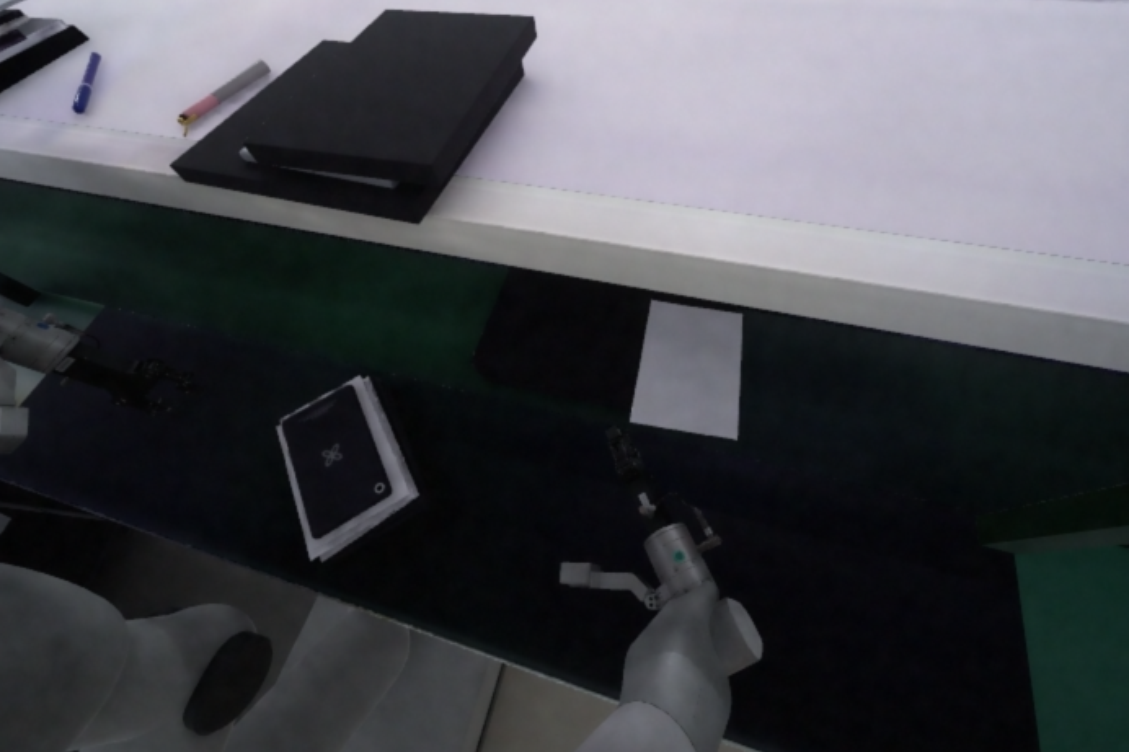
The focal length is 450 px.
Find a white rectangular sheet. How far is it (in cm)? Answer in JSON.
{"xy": [694, 358], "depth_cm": 73.6}
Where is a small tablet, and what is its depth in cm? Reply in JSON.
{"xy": [349, 478], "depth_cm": 66.3}
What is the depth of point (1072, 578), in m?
0.60
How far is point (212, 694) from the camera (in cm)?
53.3
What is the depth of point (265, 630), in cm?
132.8
